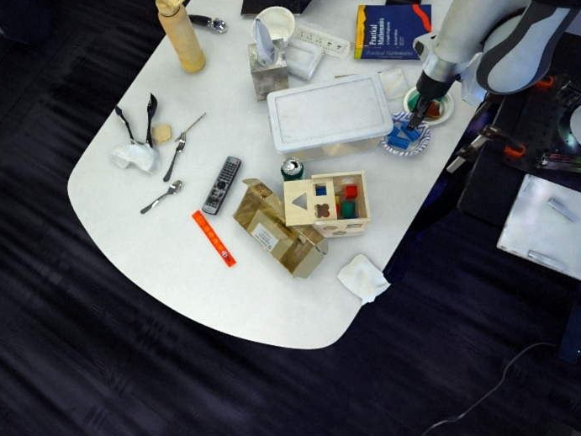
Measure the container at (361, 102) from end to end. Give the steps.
True size: about 33.9 cm
Endpoints: (269, 124), (387, 100)
Apparent size = sqrt((387 - 269)^2 + (124 - 100)^2) = 120 px
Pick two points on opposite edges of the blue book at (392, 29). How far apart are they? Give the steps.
True size: about 19.0 cm
Endpoints: (392, 5), (392, 59)
Apparent size = 59 - 5 = 54 px
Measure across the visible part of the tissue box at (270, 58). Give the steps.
True size: about 11.2 cm
Endpoints: (249, 61), (285, 56)
Apparent size = sqrt((285 - 249)^2 + (61 - 56)^2) = 36 px
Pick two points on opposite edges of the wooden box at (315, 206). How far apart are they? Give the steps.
True size: about 21.3 cm
Endpoints: (285, 209), (369, 202)
Apparent size = sqrt((369 - 285)^2 + (209 - 202)^2) = 84 px
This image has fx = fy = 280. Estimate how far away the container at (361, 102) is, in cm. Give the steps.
Depth = focal length * true size / apparent size = 280 * 33.9 / 120 = 79.1 cm
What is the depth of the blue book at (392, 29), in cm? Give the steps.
Depth = focal length * true size / apparent size = 280 * 19.0 / 54 = 98.5 cm
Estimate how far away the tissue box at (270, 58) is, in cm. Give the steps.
Depth = focal length * true size / apparent size = 280 * 11.2 / 36 = 87.1 cm
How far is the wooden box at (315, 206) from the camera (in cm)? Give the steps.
Depth = focal length * true size / apparent size = 280 * 21.3 / 84 = 71.0 cm
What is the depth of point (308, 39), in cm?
103.8
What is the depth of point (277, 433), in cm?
140.2
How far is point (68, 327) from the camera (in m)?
1.655
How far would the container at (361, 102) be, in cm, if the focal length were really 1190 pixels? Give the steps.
Depth = focal length * true size / apparent size = 1190 * 33.9 / 120 = 336.2 cm
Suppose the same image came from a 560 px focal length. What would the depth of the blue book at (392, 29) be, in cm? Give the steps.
Depth = focal length * true size / apparent size = 560 * 19.0 / 54 = 197.0 cm
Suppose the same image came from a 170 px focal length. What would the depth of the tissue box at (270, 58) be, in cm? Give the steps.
Depth = focal length * true size / apparent size = 170 * 11.2 / 36 = 52.9 cm
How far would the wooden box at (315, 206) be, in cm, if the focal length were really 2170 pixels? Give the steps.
Depth = focal length * true size / apparent size = 2170 * 21.3 / 84 = 550.2 cm
